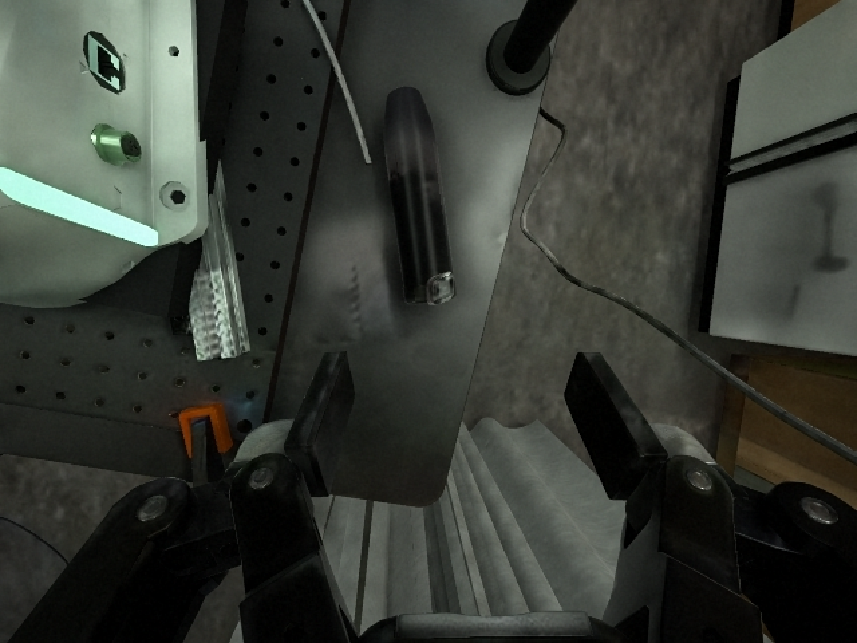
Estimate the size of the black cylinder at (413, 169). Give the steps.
Physical size ≈ 15.0 cm
Edge pixels: (402, 87), (431, 303)
Size in the image = sqrt((431 - 402)^2 + (303 - 87)^2) = 218 px
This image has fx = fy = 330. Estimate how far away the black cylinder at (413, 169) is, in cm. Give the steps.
Depth = focal length * physical size / size in the image = 330 * 15.0 / 218 = 22.7 cm
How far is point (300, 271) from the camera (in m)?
0.262
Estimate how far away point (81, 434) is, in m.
0.252
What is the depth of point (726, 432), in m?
1.204
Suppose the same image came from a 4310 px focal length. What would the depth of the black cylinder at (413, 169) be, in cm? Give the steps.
Depth = focal length * physical size / size in the image = 4310 * 15.0 / 218 = 296.6 cm
